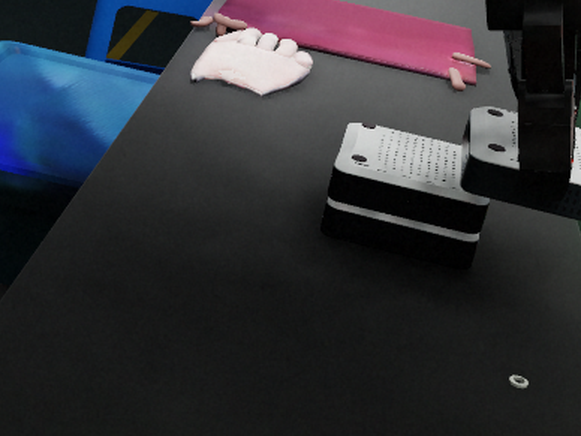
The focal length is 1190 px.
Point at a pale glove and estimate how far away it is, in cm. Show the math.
Location: (240, 51)
Edges: (203, 51), (308, 73)
Apparent span = √((308 - 203)² + (73 - 51)²) = 107 px
Actual span ≈ 9.7 cm
Distance = focal length × actual span / apparent span = 1190 × 9.7 / 107 = 107.9 cm
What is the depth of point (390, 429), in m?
0.59
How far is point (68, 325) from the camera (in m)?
0.62
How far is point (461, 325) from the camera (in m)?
0.71
